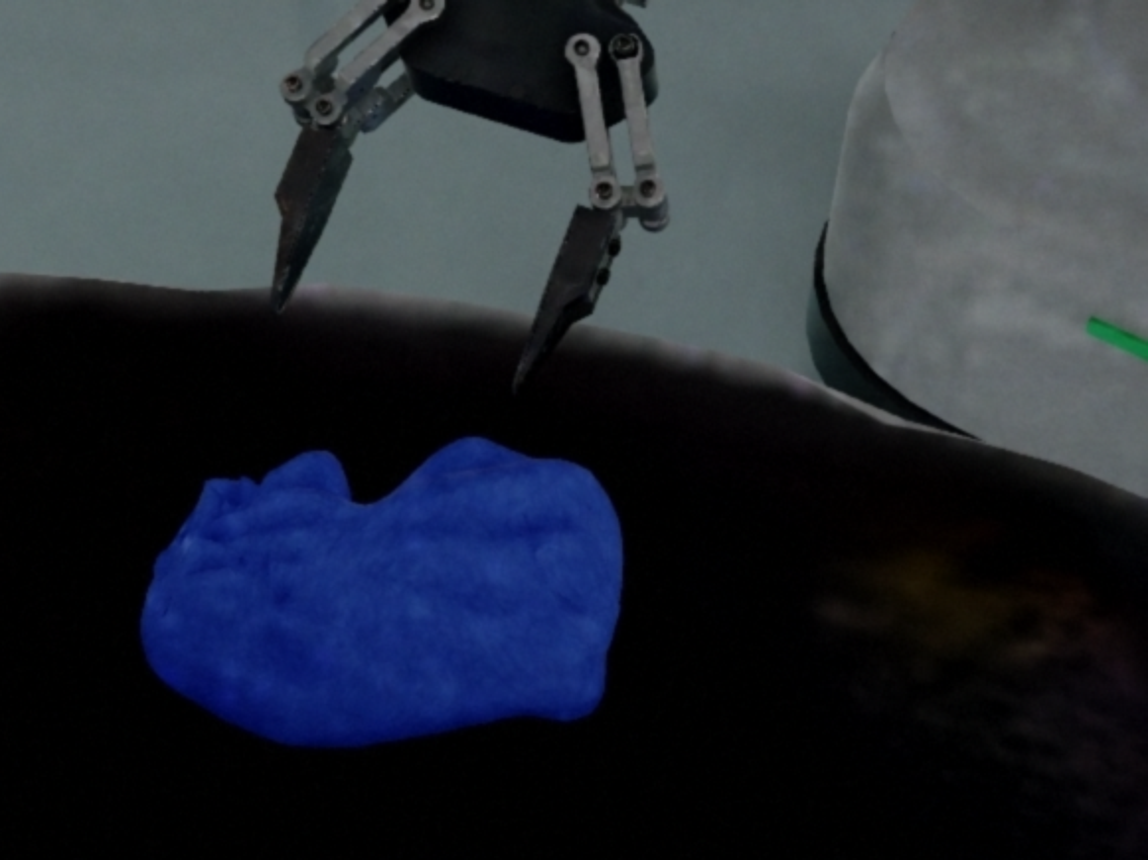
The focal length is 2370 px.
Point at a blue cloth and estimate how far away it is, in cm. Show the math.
Position in the image: (500, 566)
Opposite edges: (142, 616), (622, 573)
Span in the image = √((622 - 142)² + (616 - 573)²) = 482 px
Physical span ≈ 15.6 cm
Distance = focal length × physical span / span in the image = 2370 × 15.6 / 482 = 76.7 cm
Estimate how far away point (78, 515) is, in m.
0.810
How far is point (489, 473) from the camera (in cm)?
78.5
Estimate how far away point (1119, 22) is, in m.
1.385
